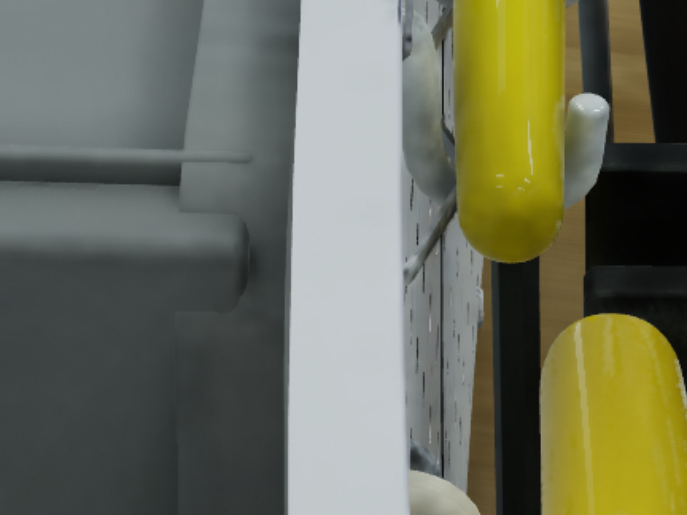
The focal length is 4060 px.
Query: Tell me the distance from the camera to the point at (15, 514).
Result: 466 mm
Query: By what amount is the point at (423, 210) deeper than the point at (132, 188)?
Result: 243 mm
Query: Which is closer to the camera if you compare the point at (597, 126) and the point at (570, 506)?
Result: the point at (570, 506)
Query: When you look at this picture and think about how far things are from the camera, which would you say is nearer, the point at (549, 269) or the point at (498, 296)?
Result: the point at (498, 296)
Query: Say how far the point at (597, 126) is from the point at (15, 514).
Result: 109 mm
